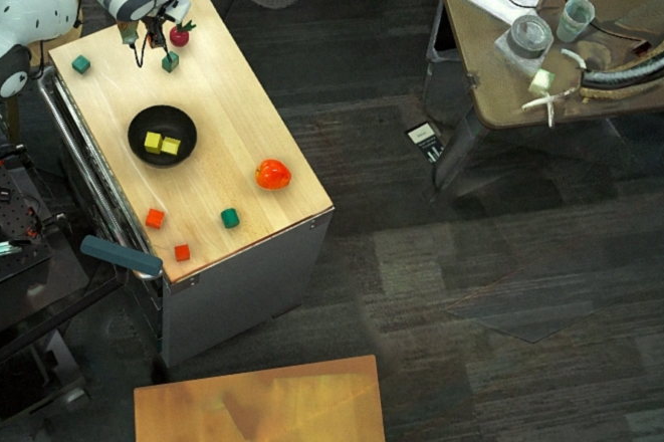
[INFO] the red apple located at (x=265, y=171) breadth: 0.3 ft.
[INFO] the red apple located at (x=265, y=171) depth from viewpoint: 9.1 ft.
